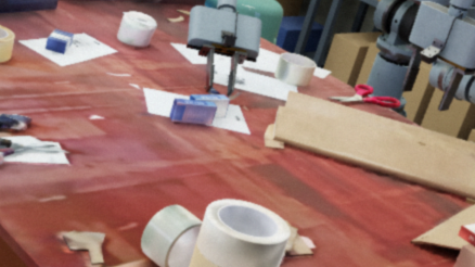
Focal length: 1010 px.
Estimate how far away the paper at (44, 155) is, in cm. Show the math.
Physical size ≈ 9.7 cm
Opposite edges: (10, 154), (65, 157)
Apparent size = √((65 − 10)² + (157 − 154)²) = 55 px
Distance from the camera = focal length × physical size ÷ apparent size = 1010 × 9.7 ÷ 55 = 178.1 cm
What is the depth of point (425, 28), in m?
2.050
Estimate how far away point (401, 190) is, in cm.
195.7
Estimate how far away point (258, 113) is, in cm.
215.3
